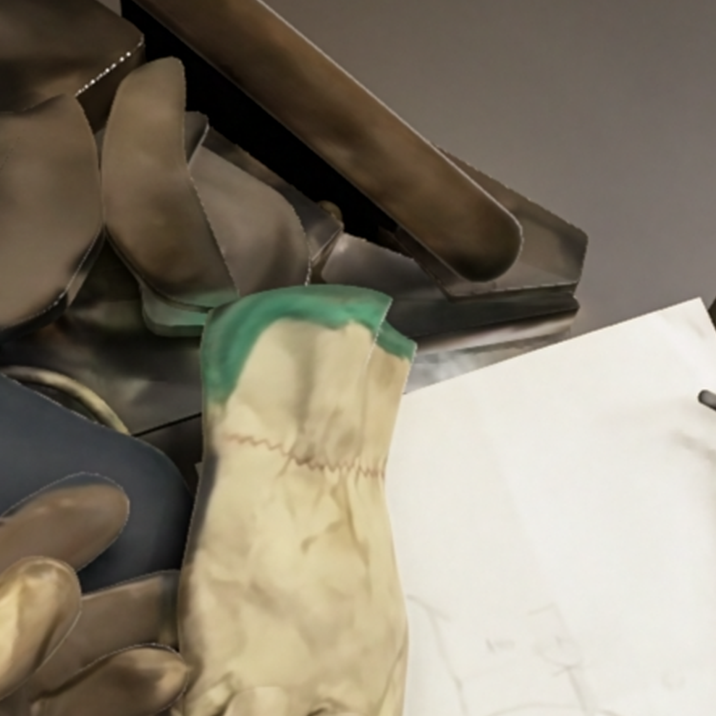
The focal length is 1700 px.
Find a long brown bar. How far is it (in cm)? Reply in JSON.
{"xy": [412, 188], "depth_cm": 70.1}
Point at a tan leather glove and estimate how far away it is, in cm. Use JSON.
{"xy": [272, 366], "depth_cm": 61.2}
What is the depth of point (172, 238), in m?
0.666
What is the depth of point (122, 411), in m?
0.699
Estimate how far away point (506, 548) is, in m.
0.691
